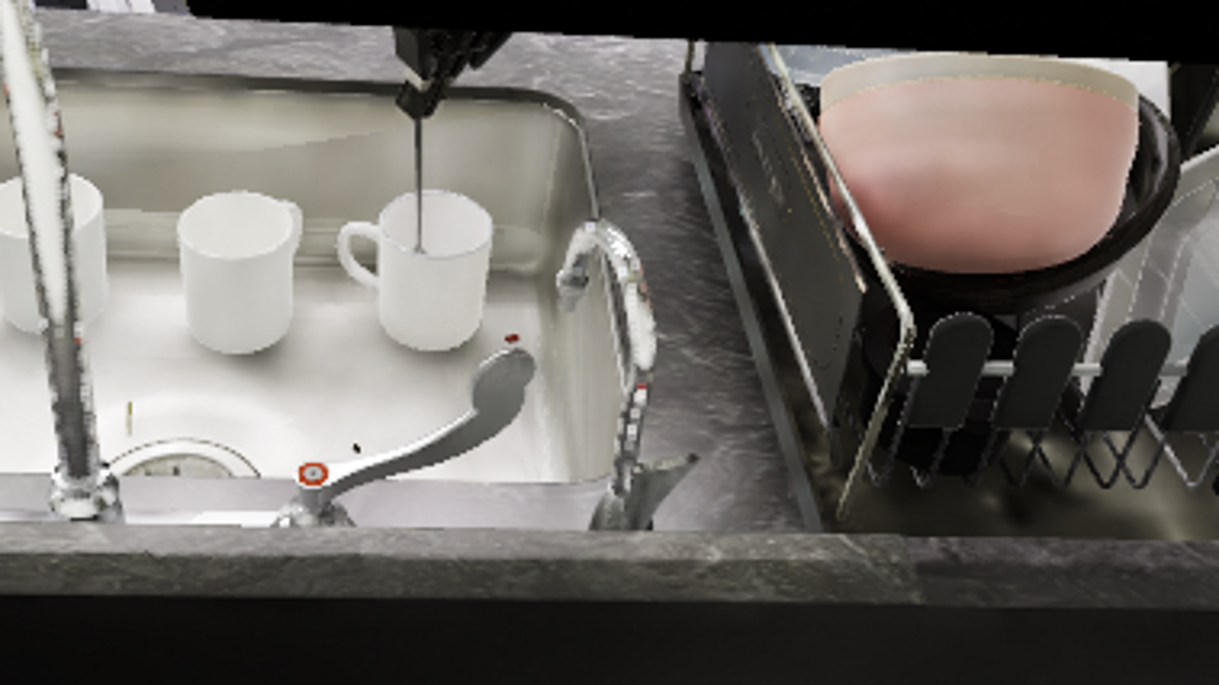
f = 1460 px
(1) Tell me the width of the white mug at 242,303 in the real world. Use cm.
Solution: 7.2 centimeters
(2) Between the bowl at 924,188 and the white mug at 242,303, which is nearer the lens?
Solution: the bowl
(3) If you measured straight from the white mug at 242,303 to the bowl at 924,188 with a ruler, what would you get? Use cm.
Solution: 49.5 centimeters
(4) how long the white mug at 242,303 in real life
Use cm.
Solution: 11.2 centimeters
